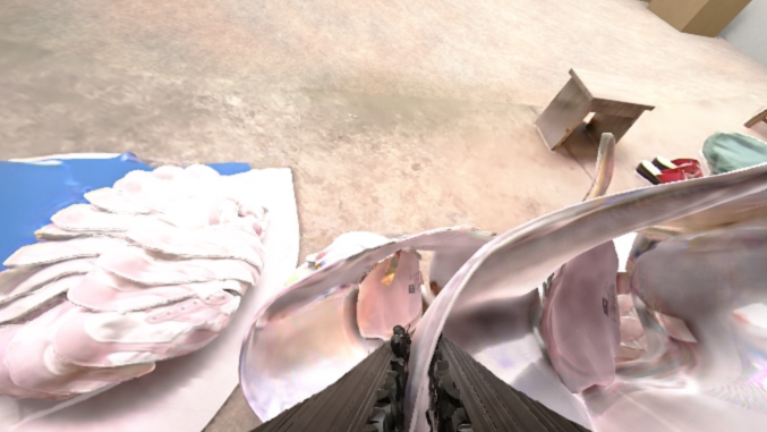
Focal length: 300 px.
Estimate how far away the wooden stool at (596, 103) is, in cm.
108.1
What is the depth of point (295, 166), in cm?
81.7
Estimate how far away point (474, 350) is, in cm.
9.8
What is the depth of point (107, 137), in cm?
73.8
